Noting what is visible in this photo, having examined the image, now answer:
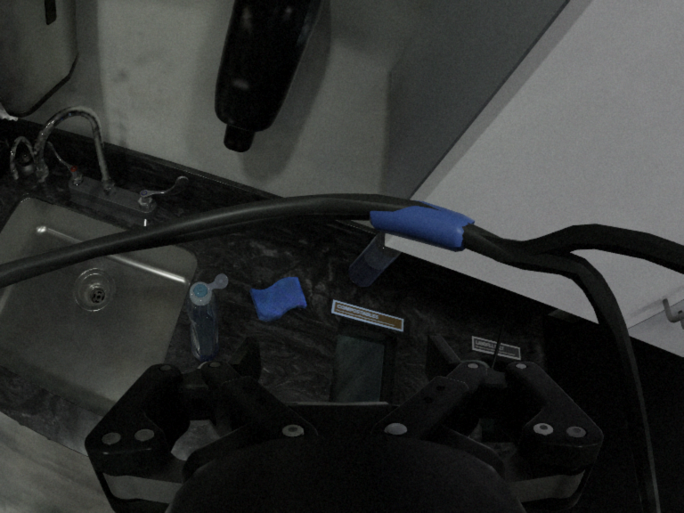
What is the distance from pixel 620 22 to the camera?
10.1 cm

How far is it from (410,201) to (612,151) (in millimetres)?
177

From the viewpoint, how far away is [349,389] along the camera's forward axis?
0.966 metres

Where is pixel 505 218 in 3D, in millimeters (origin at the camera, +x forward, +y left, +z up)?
(233, -120, 28)

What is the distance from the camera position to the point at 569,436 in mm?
67

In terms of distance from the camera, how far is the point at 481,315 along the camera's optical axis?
915 millimetres

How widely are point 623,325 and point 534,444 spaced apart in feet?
0.123

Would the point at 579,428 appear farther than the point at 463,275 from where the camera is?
No

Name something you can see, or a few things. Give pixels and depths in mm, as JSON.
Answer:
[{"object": "clear bottle", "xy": [202, 344], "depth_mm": 494}, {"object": "faucet handle", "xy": [184, 181], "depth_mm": 662}, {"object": "clear container", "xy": [373, 262], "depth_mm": 725}, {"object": "blue sponge", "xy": [265, 300], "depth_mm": 688}]

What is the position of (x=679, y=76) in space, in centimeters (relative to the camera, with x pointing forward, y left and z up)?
(10.7, -19.0, 10.2)

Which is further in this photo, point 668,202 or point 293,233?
point 293,233

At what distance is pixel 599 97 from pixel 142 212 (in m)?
0.792

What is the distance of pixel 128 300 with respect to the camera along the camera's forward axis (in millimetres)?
726

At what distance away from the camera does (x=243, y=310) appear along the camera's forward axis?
26.85 inches

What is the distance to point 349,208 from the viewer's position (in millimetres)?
97

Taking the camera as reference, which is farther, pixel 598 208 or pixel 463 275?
pixel 463 275

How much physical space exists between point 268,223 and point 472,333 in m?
0.877

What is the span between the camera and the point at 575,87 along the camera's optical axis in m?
0.139
